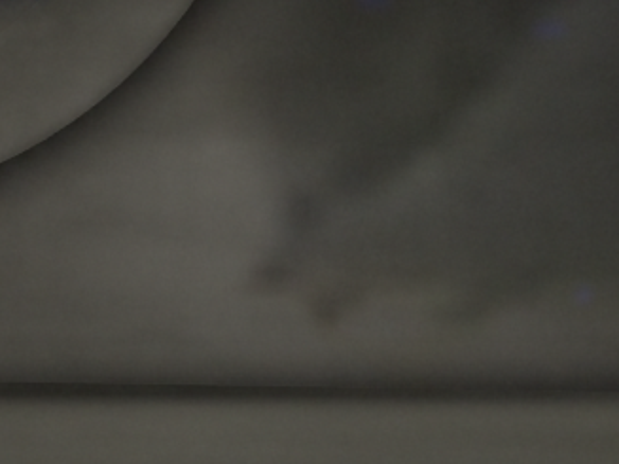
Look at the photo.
[INFO] camera range to point (55, 163): 8.7 inches.
[INFO] real distance point (307, 425) to point (572, 400): 1.8 inches.
[INFO] camera-to-point (59, 377) distance: 8.8 inches.
[INFO] point (222, 10) camera depth: 8.6 inches.
[INFO] point (82, 175) distance from lens: 8.7 inches.
[INFO] point (307, 425) observed depth: 8.1 inches.
